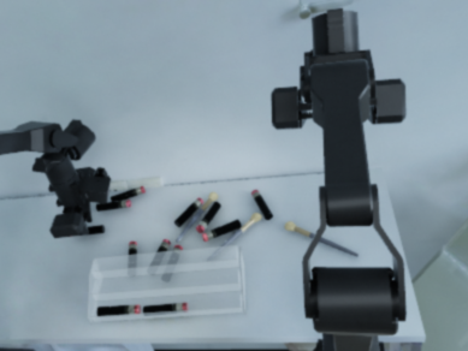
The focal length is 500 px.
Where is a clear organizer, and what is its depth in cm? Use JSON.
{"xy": [123, 286], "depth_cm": 95.9}
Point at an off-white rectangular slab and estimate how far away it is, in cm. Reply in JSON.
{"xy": [129, 184], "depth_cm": 119.7}
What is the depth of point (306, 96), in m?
0.575
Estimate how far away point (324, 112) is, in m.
0.523
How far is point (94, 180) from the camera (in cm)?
103.0
